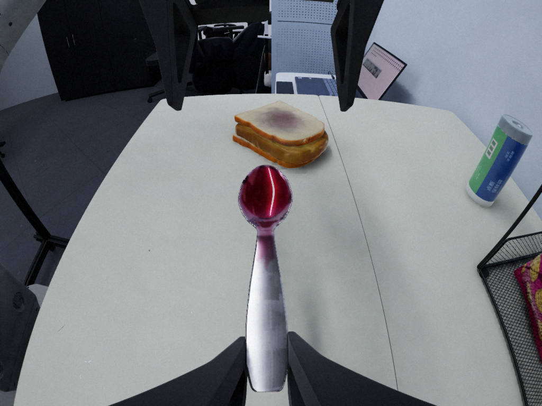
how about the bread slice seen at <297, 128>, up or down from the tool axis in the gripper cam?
Camera frame says up.

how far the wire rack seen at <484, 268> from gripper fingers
I estimate 0.329 meters.

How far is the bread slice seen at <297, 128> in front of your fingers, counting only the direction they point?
0.345 meters in the pointing direction.

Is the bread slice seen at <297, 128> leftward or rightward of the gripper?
Right, no doubt.

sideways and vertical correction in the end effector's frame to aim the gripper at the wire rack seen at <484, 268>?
You'd move 0.281 meters right and 0.049 meters down.

